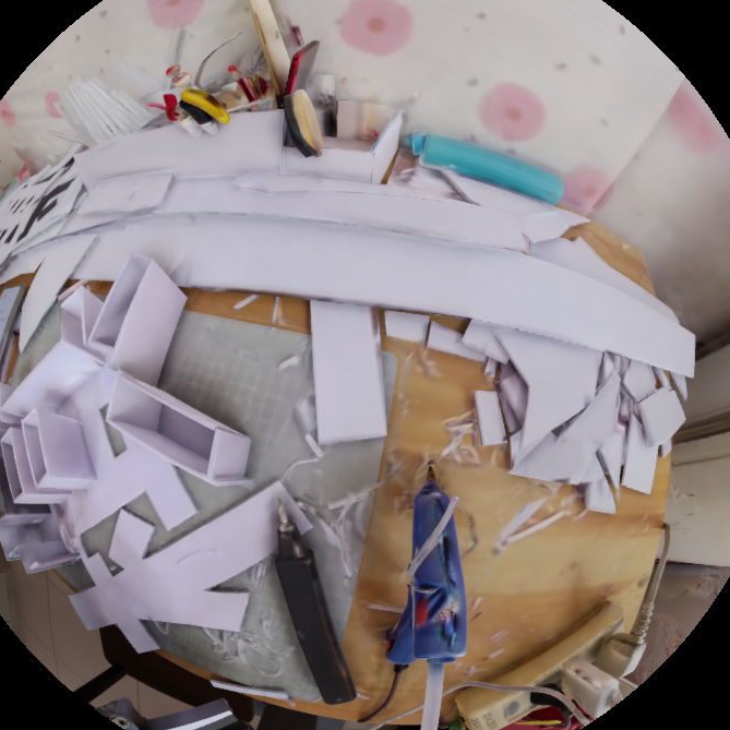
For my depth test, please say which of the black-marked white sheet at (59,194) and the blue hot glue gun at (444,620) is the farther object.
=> the black-marked white sheet
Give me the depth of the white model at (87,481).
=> 159 mm
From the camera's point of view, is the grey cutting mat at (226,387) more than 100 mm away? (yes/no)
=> yes
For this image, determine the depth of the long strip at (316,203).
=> 221 mm
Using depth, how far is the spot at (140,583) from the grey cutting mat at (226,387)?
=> 184 mm
